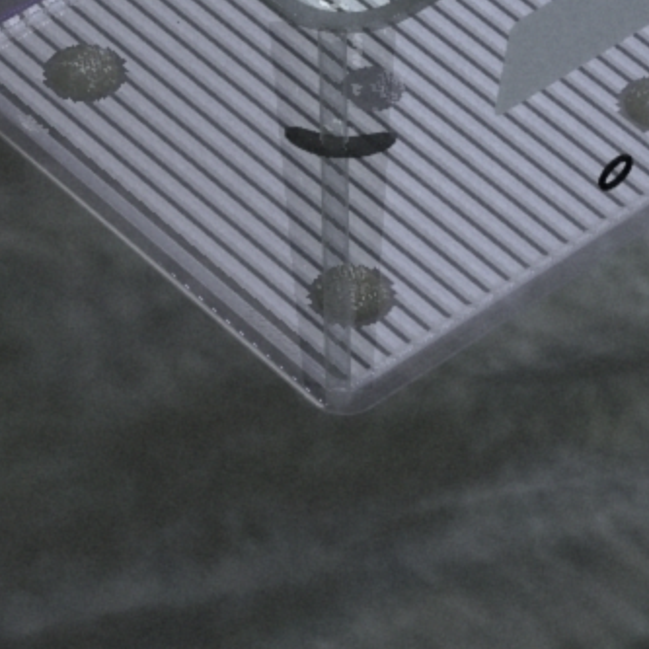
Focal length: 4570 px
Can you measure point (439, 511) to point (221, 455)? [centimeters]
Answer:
3.0 cm
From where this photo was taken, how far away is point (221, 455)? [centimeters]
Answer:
60.0 cm
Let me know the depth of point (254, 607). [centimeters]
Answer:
58.5 cm
